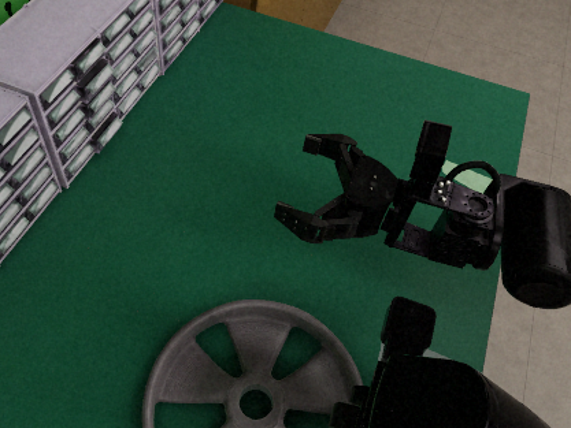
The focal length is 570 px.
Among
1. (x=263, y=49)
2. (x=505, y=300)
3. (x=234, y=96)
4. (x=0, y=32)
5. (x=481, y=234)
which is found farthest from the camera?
(x=505, y=300)

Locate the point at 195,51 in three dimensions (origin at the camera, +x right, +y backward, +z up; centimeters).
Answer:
(-19.6, -119.7, 35.5)

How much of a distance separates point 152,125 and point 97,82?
187 millimetres

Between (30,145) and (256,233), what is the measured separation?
1.246ft

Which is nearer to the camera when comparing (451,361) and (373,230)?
(451,361)

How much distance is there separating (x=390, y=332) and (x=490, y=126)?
0.683m

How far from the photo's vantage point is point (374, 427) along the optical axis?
447 mm

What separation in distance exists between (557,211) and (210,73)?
75.2 centimetres

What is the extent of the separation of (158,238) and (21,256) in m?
0.215

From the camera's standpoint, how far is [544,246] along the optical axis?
2.014 ft

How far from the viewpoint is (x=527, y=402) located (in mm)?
1714

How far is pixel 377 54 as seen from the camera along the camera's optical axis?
124.2cm

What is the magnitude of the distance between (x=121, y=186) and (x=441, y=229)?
57.0cm

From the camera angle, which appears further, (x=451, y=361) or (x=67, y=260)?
(x=67, y=260)

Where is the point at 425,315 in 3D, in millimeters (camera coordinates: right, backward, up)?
(147, -617, -106)

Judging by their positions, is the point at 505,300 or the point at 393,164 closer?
the point at 393,164

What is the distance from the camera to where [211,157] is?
1.031m

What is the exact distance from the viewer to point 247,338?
82.9 cm

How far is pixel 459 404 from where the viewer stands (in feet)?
1.335

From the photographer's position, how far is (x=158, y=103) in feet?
3.605

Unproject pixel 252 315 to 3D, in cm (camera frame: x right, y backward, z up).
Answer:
(-4.9, -85.0, -14.8)

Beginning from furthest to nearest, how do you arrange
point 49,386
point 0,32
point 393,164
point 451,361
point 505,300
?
point 505,300 > point 393,164 > point 0,32 > point 49,386 > point 451,361

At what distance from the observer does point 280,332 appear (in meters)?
0.842
